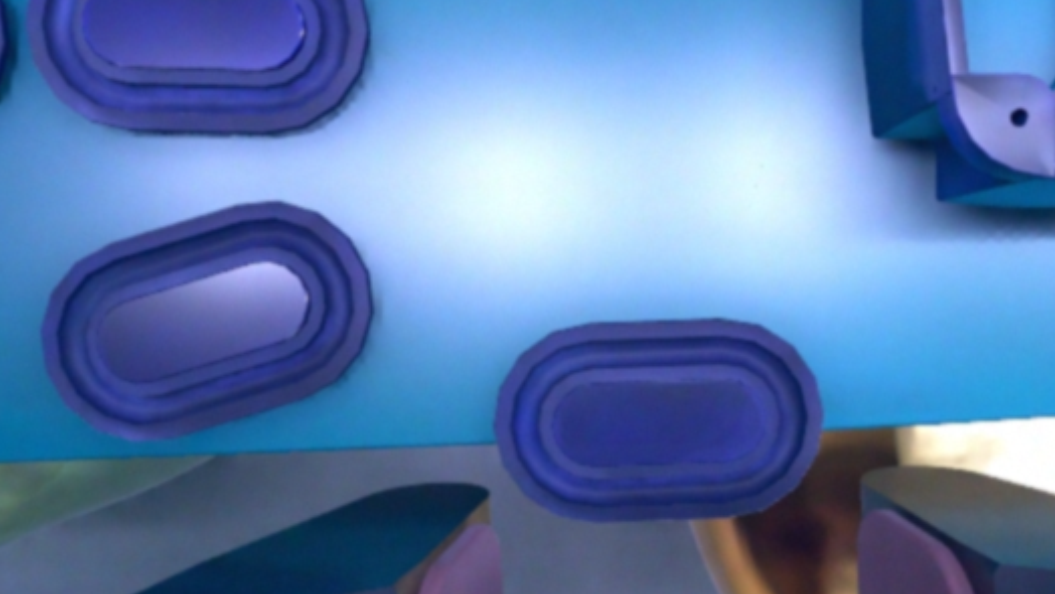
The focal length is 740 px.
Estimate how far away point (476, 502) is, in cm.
11.3
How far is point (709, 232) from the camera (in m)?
0.12
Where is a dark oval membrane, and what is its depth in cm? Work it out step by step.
Location: (135, 357)
Endpoints: (46, 369), (368, 272)
Apparent span = √((368 - 46)² + (369 - 272)²) = 336 px
Real span ≈ 5.2 cm
Depth = focal length × real span / apparent span = 740 × 5.2 / 336 = 11.5 cm
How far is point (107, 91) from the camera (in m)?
0.11
